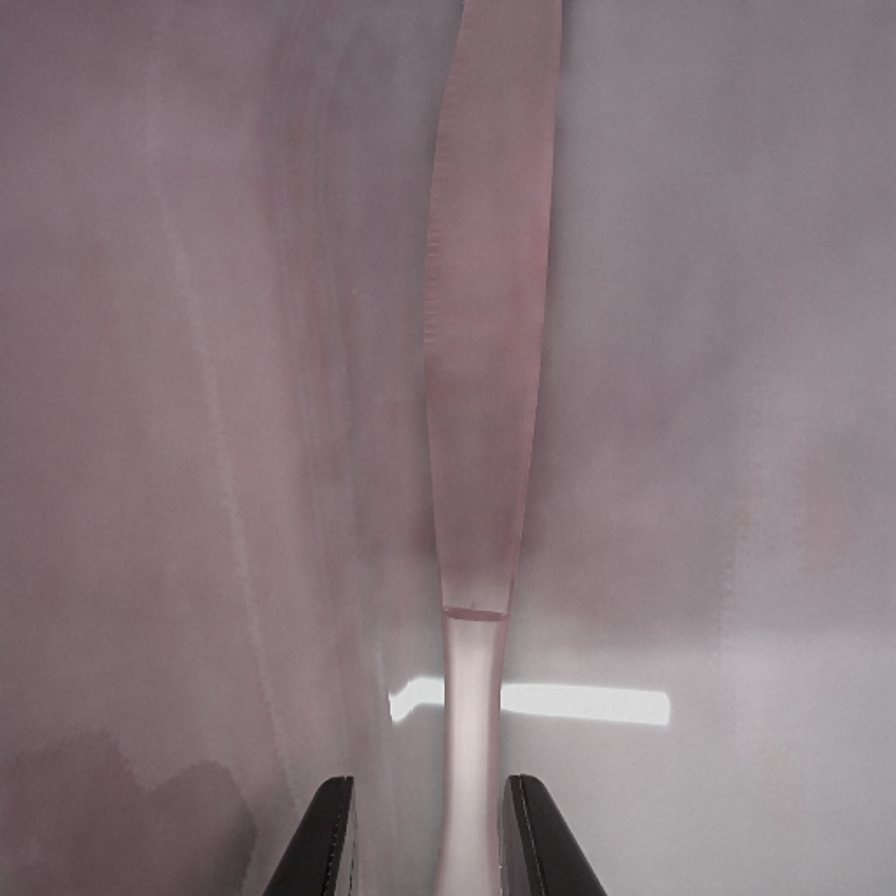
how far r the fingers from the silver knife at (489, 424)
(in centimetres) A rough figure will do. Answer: 5 centimetres
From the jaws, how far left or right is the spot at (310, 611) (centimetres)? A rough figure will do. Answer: 2 centimetres left
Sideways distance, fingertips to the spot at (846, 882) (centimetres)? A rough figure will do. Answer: 7 centimetres right
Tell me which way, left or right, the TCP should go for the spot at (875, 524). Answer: right
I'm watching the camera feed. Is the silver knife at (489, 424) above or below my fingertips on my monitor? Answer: above
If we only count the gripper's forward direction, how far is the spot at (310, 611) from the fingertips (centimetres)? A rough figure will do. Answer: 2 centimetres
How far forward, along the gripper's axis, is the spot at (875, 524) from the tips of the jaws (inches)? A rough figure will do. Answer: 1 inch
